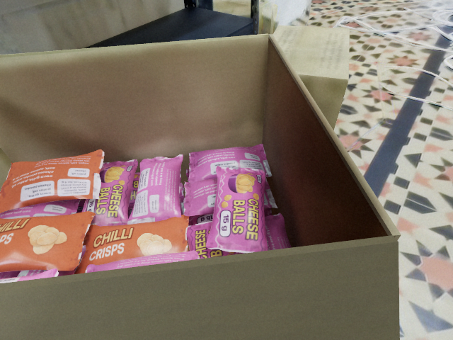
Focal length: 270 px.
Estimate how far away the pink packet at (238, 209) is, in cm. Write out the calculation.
Actual size ~ 6.4 cm
Edges: (213, 208), (263, 211)
Size in pixels = sqrt((263 - 213)**2 + (211 - 208)**2) = 50 px
Distance from the camera = focal length * actual size / size in pixels = 270 * 6.4 / 50 = 34.6 cm
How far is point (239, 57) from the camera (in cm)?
37.2
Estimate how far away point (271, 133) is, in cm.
40.3
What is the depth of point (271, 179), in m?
0.441
